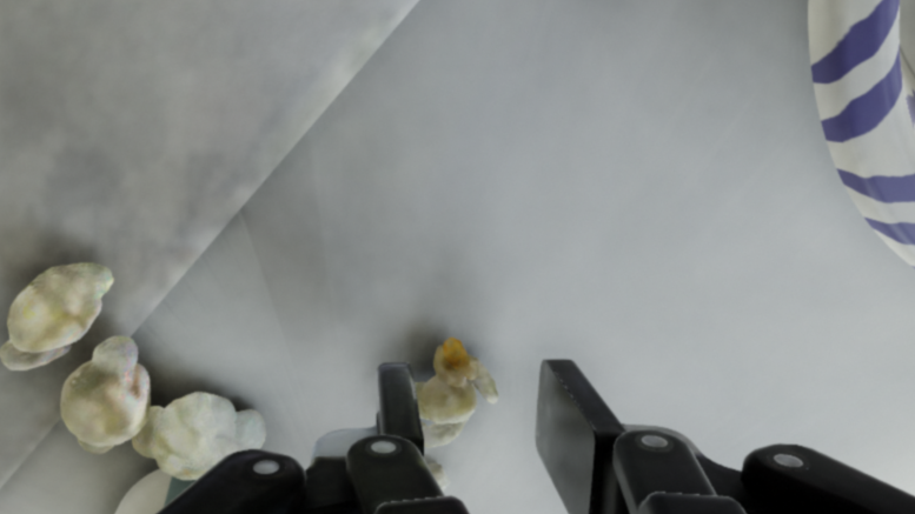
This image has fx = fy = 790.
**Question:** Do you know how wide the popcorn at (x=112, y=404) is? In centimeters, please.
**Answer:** 2.1cm

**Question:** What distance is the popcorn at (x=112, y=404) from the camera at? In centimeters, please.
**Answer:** 17.0cm

